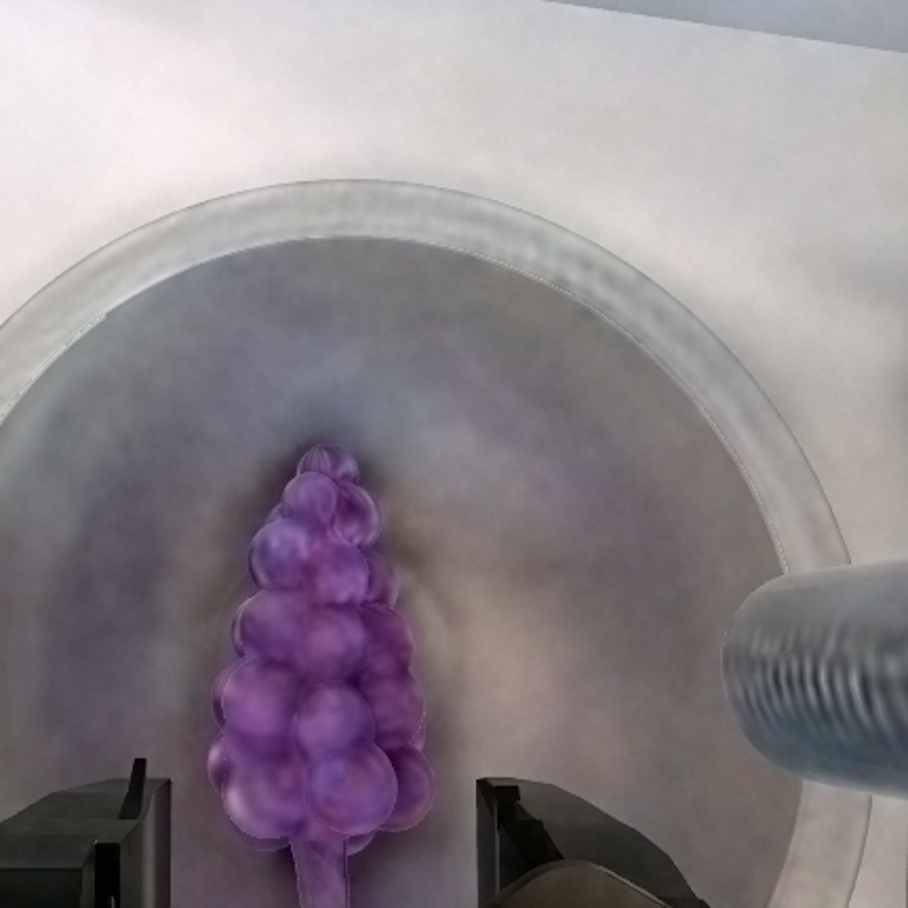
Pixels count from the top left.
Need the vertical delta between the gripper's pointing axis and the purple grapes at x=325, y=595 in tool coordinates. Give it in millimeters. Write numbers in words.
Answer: Up thirty-two millimetres
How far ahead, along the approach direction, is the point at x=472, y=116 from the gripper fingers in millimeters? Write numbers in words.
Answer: Twenty-eight millimetres
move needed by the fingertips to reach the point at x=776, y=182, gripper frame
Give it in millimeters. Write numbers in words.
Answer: Right eighty-three millimetres, then up one hundred six millimetres, then forward twenty-six millimetres
